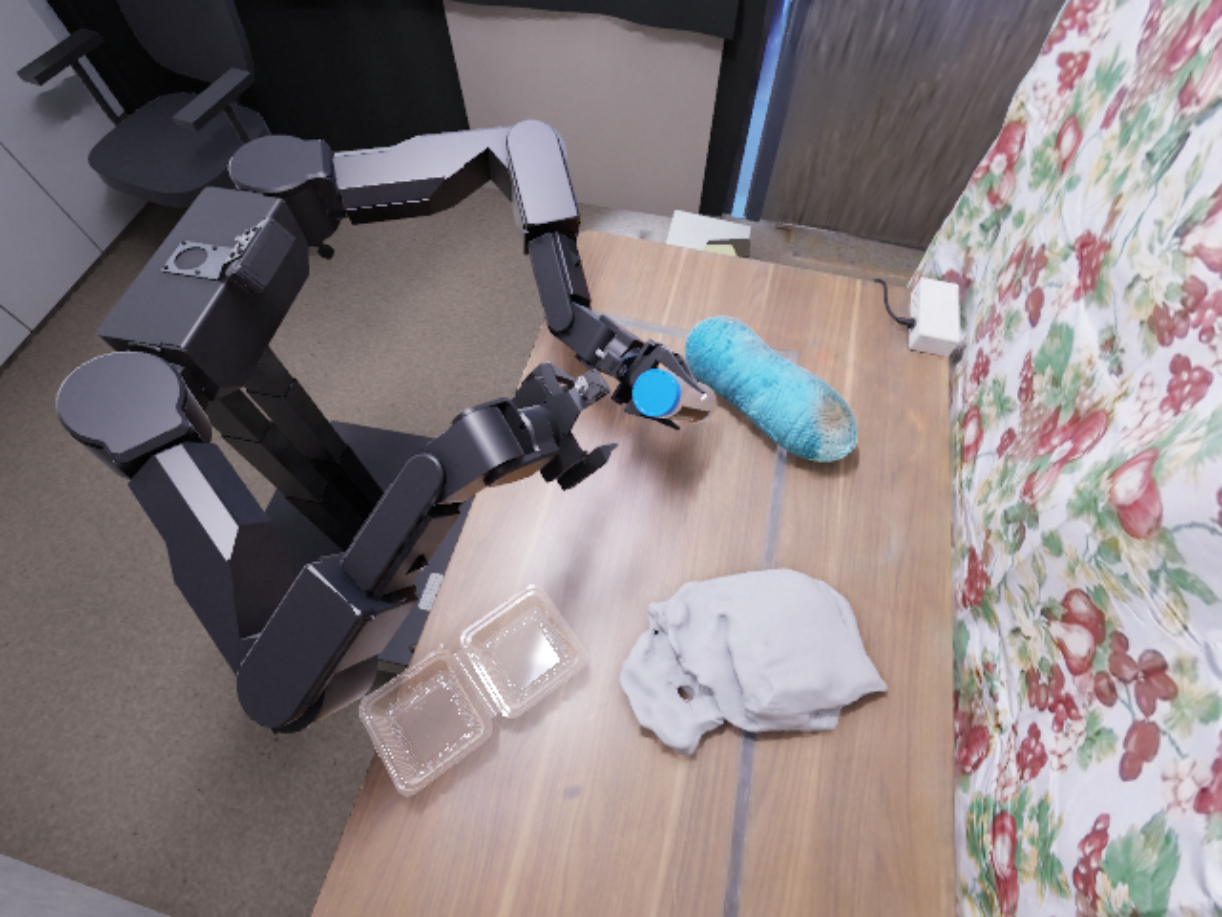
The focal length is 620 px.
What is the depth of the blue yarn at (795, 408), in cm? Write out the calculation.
True size ≈ 32.2 cm
Edge pixels: (690, 332), (852, 450)
Apparent size = √((852 − 690)² + (450 − 332)²) = 200 px
Depth = focal length × true size ÷ apparent size = 620 × 32.2 ÷ 200 = 99.8 cm
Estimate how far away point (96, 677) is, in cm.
170.1
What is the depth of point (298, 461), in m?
1.19
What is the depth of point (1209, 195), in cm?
59.0
